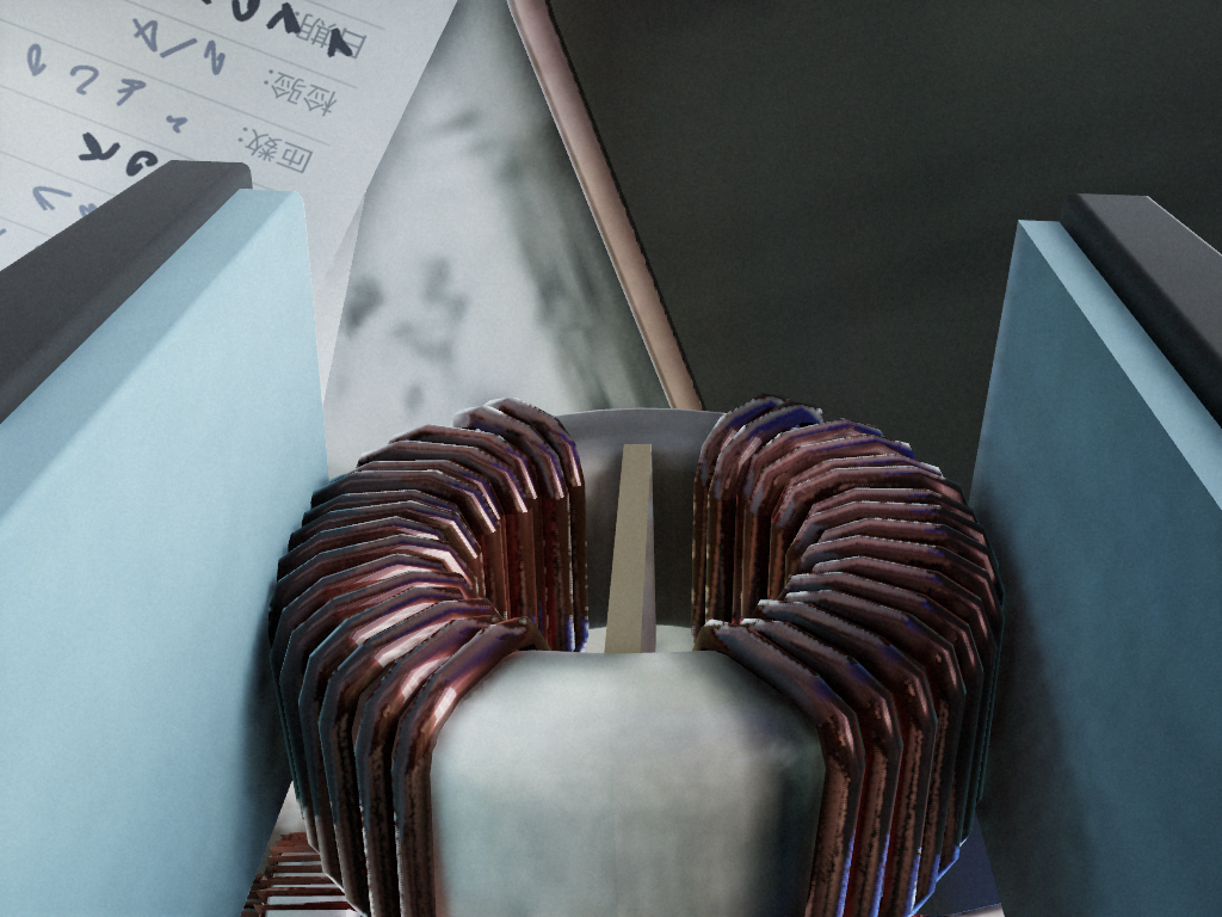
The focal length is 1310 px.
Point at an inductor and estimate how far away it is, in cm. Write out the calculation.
Position in the image: (481, 645)
Edges: (269, 654), (999, 654)
Size in pixels = 999 - 269 = 730 px
Actual size ≈ 3.3 cm
Distance = focal length · actual size / size in pixels = 1310 · 3.3 / 730 = 5.9 cm
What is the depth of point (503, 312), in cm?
16.2
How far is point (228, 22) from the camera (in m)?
0.137
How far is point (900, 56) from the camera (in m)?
0.137
